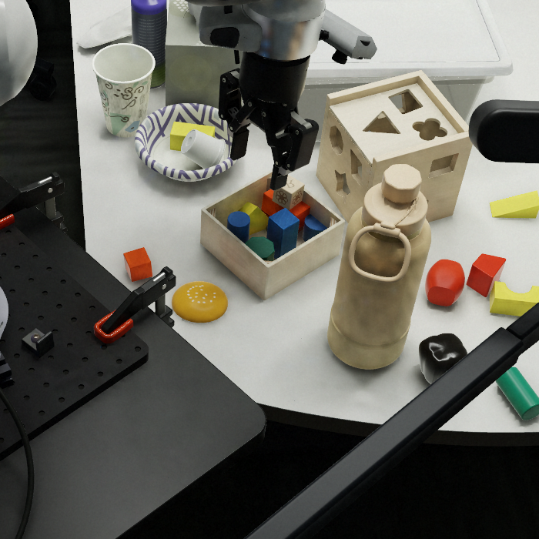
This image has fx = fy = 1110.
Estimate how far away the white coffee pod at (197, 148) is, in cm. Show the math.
Actual size ≈ 5.9 cm
Opposite edges: (182, 143), (221, 157)
Size in pixels = √((221 − 182)² + (157 − 143)²) = 41 px
Distance = focal length × actual size ÷ size in pixels = 1110 × 5.9 ÷ 41 = 159.7 cm
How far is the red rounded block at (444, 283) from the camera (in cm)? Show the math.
Actual size ≈ 5.8 cm
Opposite edges: (439, 304), (450, 260)
Size in pixels = √((450 − 439)² + (304 − 260)²) = 45 px
Distance = focal length × actual size ÷ size in pixels = 1110 × 5.8 ÷ 45 = 143.1 cm
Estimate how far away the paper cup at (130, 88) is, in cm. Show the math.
Actual size ≈ 7.3 cm
Opposite edges: (100, 96), (150, 83)
Size in pixels = √((150 − 100)² + (96 − 83)²) = 52 px
Distance = focal length × actual size ÷ size in pixels = 1110 × 7.3 ÷ 52 = 155.8 cm
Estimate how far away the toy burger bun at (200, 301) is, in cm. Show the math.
Actual size ≈ 7.1 cm
Opposite edges: (171, 301), (227, 301)
Size in pixels = 227 − 171 = 56 px
Distance = focal length × actual size ÷ size in pixels = 1110 × 7.1 ÷ 56 = 140.7 cm
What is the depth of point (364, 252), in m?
1.204
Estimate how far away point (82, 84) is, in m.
1.674
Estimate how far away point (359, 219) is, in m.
1.214
